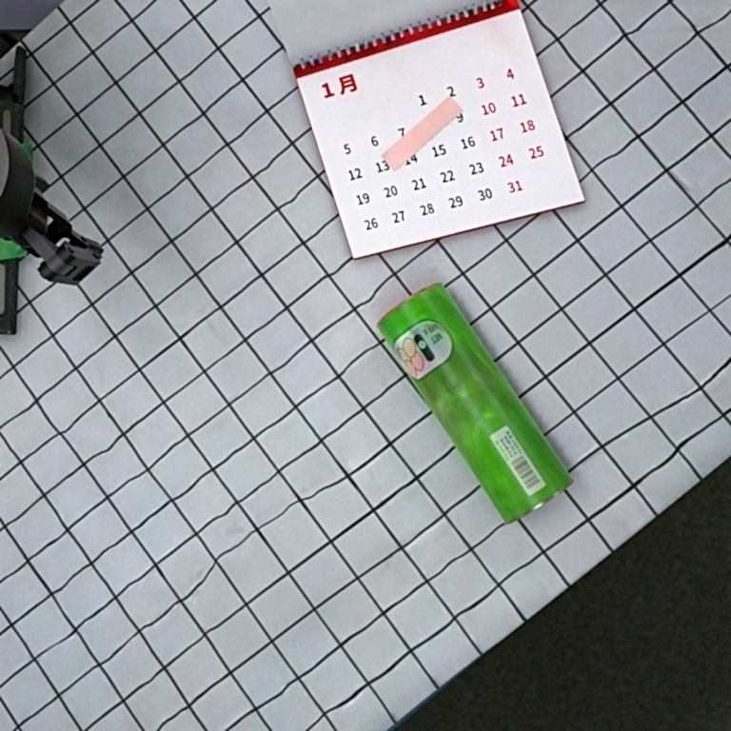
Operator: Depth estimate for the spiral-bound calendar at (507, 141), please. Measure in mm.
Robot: 851
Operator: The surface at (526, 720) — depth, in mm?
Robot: 1522
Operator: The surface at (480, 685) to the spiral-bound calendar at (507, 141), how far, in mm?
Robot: 970
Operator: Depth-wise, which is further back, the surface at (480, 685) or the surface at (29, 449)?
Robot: surface at (480, 685)
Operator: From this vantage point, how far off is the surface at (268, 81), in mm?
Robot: 891
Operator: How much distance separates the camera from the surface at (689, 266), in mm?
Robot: 831
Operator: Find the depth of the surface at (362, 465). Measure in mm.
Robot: 857
